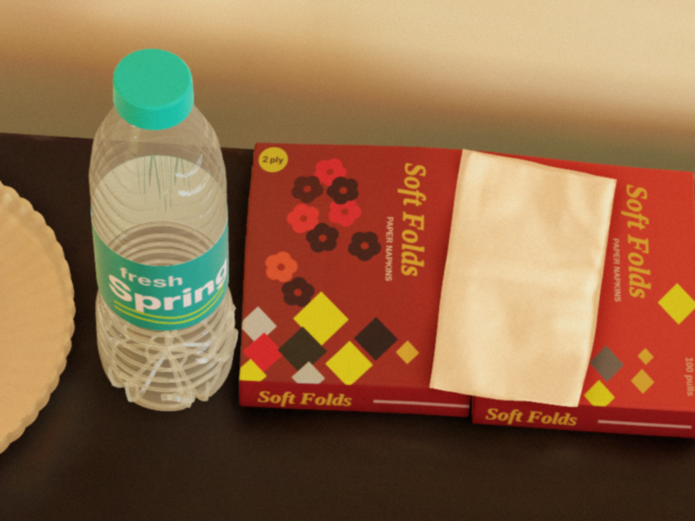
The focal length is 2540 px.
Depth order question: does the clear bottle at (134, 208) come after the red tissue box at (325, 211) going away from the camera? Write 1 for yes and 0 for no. 0
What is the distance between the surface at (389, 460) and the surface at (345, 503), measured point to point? About 30 mm
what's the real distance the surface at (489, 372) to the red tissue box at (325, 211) About 115 mm
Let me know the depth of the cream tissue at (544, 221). About 1193 mm
